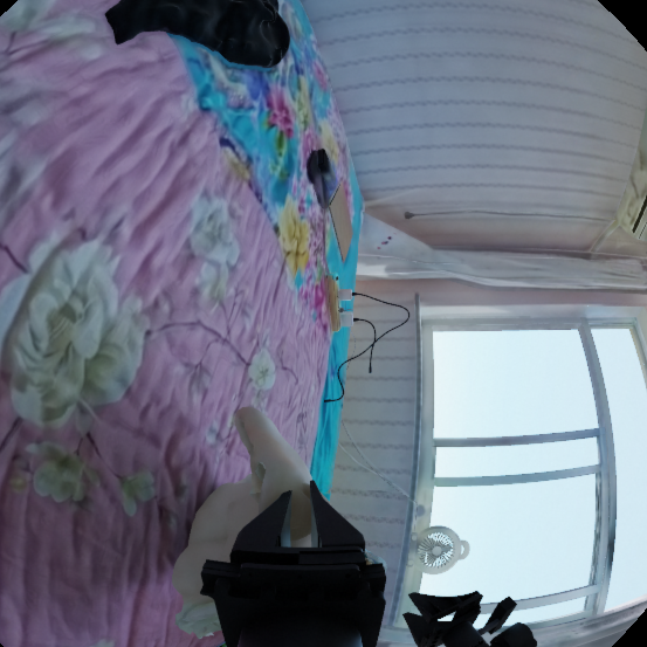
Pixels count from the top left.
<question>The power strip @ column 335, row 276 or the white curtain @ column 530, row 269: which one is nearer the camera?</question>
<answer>The power strip.</answer>
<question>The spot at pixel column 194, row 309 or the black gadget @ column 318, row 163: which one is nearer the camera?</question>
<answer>The spot at pixel column 194, row 309.</answer>
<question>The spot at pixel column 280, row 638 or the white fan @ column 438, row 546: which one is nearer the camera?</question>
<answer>The spot at pixel column 280, row 638.</answer>
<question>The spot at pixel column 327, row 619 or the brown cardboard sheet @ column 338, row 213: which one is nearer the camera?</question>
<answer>The spot at pixel column 327, row 619.</answer>
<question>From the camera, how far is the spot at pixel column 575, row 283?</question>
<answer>1364 mm.</answer>
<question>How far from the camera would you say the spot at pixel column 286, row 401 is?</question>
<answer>601 mm.</answer>
